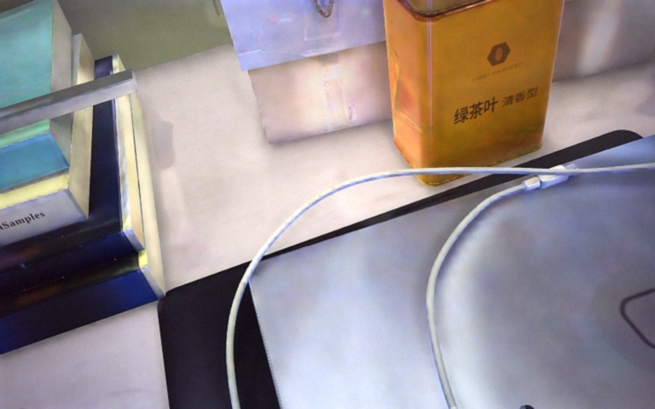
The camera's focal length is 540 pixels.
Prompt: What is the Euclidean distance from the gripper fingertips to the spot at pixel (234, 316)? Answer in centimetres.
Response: ~17.3 cm

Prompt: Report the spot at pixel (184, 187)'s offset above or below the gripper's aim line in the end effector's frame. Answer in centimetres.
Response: 7.0 cm down

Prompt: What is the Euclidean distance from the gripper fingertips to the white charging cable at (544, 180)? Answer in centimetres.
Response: ~23.2 cm

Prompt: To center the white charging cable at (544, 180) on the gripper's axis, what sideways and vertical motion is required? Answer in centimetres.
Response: 13.0 cm to the right; 3.0 cm down

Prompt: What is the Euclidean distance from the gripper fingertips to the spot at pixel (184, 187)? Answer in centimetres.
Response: ~29.7 cm

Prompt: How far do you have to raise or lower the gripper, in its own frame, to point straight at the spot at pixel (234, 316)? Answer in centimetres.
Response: 8.4 cm down

